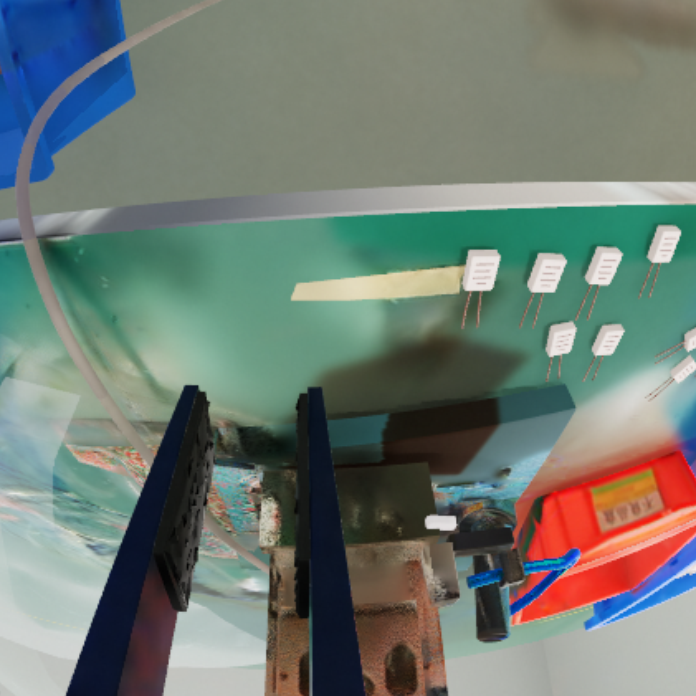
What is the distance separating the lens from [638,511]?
0.899 ft

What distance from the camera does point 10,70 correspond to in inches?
12.42

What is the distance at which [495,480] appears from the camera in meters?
0.244

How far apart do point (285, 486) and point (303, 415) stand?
105 millimetres

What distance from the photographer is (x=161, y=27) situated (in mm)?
213

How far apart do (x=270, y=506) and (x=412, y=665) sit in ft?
0.294

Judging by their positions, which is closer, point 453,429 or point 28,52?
point 453,429

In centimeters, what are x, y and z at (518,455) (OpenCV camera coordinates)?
(8.5, 5.6, 22.8)

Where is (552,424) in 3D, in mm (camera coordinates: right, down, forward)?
(96, 38, 211)

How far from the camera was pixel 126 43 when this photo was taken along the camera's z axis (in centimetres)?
18.4

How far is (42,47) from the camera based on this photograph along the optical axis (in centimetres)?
35.0

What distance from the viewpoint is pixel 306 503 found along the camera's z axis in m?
0.091

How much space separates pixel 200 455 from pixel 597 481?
0.952ft

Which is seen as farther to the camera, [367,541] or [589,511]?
[589,511]

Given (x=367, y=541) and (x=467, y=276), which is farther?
(x=367, y=541)

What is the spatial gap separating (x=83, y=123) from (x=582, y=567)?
24.98 inches

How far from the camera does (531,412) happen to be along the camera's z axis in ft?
0.678

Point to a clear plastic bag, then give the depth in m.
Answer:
(32, 589), 0.215 m
